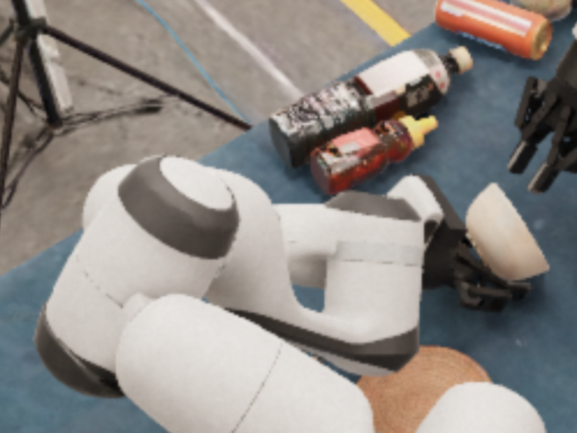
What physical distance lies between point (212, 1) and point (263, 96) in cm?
29.2

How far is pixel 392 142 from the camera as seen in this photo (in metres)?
2.15

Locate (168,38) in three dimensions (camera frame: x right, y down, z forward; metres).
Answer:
(-0.229, -0.340, 3.453)

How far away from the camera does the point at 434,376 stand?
1960 mm

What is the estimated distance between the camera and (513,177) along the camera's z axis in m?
2.15

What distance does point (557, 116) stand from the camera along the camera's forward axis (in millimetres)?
1969

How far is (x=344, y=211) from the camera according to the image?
1.79 metres

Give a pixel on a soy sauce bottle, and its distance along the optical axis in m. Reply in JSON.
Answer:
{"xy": [390, 82], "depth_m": 2.185}

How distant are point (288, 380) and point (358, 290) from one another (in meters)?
0.40

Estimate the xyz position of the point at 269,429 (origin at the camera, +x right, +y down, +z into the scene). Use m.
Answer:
(-0.014, 0.163, 1.369)

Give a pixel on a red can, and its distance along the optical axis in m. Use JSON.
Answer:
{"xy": [534, 40], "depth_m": 2.240}

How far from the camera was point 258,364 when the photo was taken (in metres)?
1.38

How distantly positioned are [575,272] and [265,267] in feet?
1.78

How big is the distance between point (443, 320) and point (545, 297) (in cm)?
12.0

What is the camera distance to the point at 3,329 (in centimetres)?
208.2

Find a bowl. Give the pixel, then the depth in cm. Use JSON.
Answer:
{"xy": [490, 211], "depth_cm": 195.7}

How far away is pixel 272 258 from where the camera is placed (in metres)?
1.63
